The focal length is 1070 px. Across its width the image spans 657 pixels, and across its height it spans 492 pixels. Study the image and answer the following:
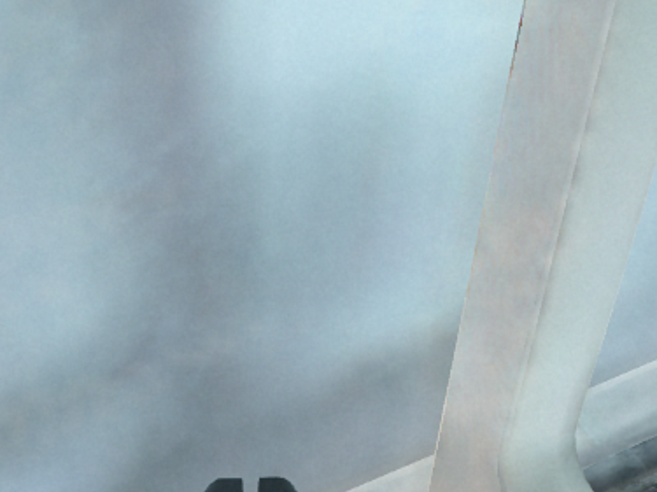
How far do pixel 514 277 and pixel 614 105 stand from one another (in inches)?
1.30

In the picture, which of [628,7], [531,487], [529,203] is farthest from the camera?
[531,487]

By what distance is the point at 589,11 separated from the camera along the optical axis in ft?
0.407

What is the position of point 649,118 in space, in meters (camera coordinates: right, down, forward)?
(0.040, -0.016, 0.136)

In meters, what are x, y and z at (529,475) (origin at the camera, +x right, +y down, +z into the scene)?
(0.033, 0.037, 0.177)

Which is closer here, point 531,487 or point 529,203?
point 529,203

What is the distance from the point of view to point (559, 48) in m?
0.131

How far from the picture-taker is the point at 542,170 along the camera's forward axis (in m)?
0.141

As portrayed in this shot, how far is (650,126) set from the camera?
0.137 m

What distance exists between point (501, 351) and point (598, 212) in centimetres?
3.0

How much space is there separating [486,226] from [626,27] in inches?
1.65

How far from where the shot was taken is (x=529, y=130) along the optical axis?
0.141 metres

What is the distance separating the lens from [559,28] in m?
0.130

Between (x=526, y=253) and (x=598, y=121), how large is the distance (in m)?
0.025

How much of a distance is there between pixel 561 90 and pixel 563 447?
70 mm

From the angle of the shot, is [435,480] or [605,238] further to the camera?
[435,480]

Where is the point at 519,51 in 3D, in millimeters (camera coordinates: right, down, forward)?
(24, -25, 138)

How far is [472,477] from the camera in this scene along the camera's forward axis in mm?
184

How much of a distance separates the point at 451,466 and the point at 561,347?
0.039 metres

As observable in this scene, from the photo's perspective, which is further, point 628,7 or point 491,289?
point 491,289

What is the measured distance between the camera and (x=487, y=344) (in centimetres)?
16.7

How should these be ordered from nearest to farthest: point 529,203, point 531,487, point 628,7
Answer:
1. point 628,7
2. point 529,203
3. point 531,487

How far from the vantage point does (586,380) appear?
170mm
